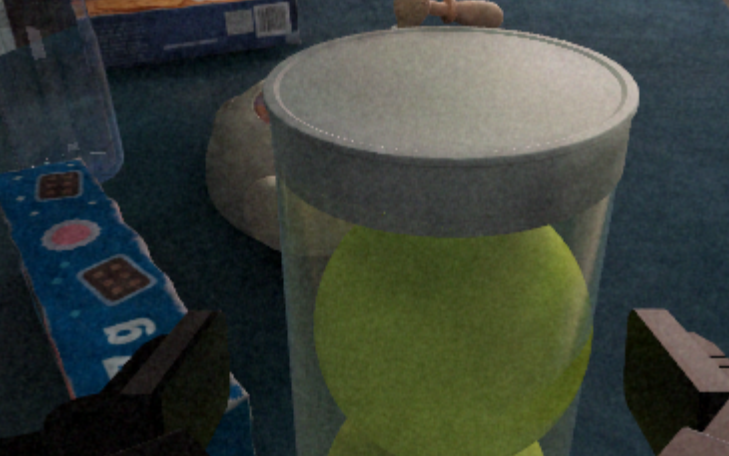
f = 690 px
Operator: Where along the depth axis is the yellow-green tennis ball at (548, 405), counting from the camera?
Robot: 146 mm
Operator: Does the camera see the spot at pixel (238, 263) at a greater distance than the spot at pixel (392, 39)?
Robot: yes
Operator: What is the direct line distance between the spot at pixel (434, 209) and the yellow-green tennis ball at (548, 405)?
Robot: 58 mm
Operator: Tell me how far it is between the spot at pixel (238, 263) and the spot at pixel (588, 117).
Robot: 278 mm
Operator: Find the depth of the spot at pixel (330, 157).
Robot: 120 mm
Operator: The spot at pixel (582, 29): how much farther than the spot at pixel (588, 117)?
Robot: 602 mm
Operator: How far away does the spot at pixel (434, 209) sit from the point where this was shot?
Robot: 116 mm
